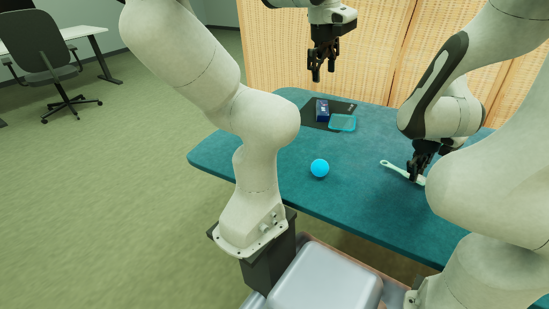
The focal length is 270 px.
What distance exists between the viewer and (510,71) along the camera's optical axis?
1.10 meters

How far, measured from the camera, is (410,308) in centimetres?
55.5

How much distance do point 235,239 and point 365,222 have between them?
1.205 ft

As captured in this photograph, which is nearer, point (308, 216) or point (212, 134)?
point (212, 134)

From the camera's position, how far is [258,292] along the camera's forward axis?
3.151ft

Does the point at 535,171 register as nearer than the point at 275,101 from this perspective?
Yes

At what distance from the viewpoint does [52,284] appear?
4.797ft

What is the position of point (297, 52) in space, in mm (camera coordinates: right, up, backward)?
(136, 605, -1604)

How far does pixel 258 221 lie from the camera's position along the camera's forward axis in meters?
0.69

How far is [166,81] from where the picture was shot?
419mm

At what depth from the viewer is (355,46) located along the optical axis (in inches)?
54.45

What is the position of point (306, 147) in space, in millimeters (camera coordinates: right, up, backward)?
(128, 29, -1086)

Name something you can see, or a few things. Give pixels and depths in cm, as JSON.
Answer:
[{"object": "dark blue box", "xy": [324, 109], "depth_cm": 126.2}, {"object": "clear blue plastic lid", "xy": [350, 123], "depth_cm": 120.3}]

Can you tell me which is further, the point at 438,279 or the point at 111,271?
the point at 111,271

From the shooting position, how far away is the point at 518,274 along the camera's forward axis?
14.17 inches

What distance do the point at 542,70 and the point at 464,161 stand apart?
4.88 inches

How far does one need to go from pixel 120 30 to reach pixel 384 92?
1.32 m

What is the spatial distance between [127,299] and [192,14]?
148.7 centimetres
